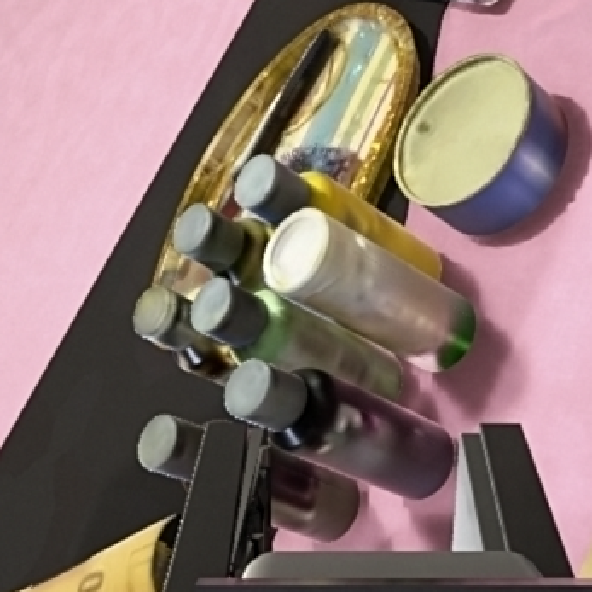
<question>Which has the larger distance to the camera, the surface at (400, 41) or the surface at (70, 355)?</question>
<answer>the surface at (70, 355)</answer>
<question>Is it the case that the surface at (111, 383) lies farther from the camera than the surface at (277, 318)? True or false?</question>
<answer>true</answer>
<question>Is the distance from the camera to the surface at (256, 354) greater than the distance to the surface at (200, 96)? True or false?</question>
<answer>false</answer>
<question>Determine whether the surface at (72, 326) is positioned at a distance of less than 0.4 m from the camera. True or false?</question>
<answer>false</answer>
